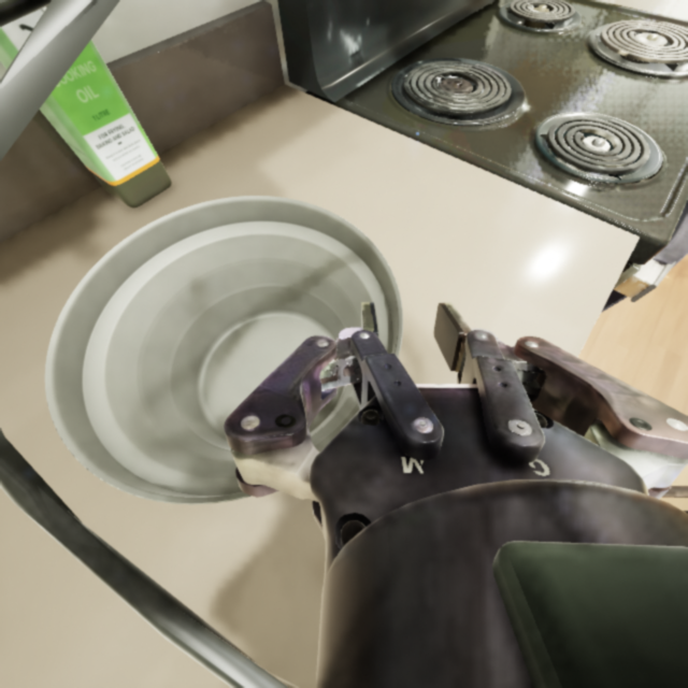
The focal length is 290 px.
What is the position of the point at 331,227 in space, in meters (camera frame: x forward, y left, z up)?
(0.232, 0.010, 0.093)

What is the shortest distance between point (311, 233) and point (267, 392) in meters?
0.187

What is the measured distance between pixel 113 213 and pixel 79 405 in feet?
1.127

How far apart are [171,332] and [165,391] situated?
52 mm

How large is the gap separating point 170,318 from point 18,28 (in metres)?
0.277

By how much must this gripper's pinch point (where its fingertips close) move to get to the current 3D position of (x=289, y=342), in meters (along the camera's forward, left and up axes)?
(0.130, 0.092, -0.015)

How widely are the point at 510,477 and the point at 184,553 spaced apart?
0.258 meters

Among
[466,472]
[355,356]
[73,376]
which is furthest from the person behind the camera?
[73,376]

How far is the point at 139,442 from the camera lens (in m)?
0.179

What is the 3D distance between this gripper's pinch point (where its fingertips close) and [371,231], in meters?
0.239

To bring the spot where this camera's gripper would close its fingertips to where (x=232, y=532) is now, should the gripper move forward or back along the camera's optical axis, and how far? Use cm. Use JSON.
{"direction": "forward", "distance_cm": 5.8}

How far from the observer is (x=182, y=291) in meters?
0.250

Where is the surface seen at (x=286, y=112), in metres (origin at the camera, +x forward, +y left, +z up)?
(0.502, 0.100, 0.401)

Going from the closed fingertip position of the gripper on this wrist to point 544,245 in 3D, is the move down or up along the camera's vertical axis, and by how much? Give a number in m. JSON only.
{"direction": "up", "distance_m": 0.106}

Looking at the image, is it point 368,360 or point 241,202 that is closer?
point 368,360

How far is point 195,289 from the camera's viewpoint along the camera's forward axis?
25.8 cm

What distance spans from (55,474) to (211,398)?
139 millimetres

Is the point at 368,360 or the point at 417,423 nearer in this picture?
the point at 417,423

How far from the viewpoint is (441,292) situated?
1.081 ft

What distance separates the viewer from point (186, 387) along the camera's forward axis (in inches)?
10.36

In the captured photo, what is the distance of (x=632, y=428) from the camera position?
0.266 feet

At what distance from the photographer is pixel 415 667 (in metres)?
0.033

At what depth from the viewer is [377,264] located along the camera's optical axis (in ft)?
0.691

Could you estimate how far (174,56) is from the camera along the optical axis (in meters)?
0.402

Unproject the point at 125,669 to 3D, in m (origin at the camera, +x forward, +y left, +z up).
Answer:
(0.196, 0.148, -0.219)

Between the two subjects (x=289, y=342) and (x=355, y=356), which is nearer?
(x=355, y=356)

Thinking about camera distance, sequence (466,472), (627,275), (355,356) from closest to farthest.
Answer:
(466,472), (355,356), (627,275)
